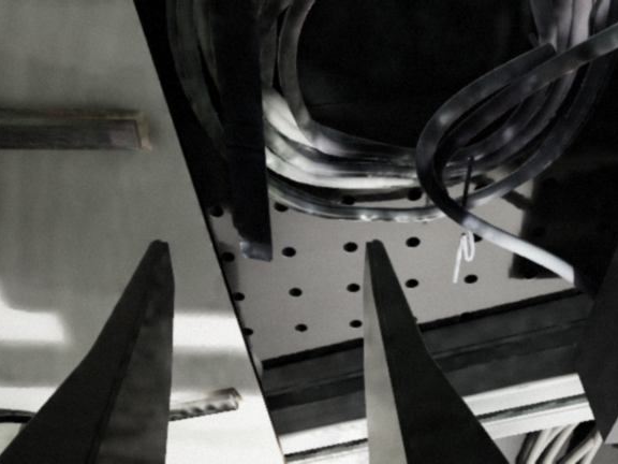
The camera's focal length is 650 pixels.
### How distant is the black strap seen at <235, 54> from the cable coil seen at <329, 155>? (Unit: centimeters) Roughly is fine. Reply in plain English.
I get 5 cm.

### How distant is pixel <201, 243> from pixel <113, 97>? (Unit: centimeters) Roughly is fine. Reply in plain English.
I get 5 cm.

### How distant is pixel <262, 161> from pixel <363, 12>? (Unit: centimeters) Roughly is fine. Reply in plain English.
I get 5 cm.

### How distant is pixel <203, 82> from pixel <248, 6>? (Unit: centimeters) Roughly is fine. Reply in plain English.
I get 4 cm.

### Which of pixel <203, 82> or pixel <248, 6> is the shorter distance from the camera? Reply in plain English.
That would be pixel <248, 6>.

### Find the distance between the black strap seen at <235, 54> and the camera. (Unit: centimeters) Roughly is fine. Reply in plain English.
Approximately 18 cm.

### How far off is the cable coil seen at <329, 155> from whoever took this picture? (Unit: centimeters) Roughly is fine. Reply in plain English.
22 cm.

